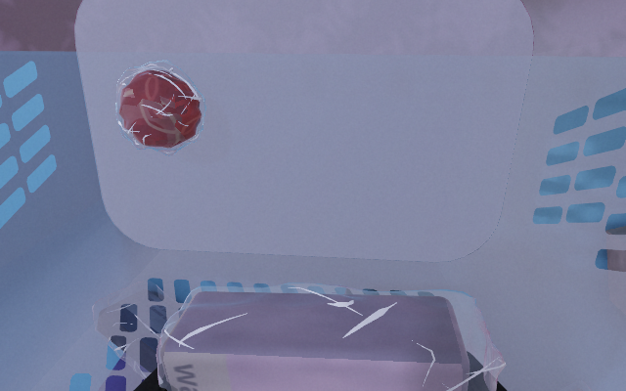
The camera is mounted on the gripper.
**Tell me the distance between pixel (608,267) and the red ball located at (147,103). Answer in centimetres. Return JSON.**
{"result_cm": 26.1}

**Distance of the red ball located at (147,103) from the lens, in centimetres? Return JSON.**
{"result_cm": 17.4}

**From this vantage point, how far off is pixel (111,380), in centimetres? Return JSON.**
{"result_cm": 22.5}

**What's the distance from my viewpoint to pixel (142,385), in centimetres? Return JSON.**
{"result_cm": 8.4}

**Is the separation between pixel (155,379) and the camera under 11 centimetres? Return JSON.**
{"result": true}

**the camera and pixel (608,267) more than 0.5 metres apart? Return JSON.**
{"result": false}

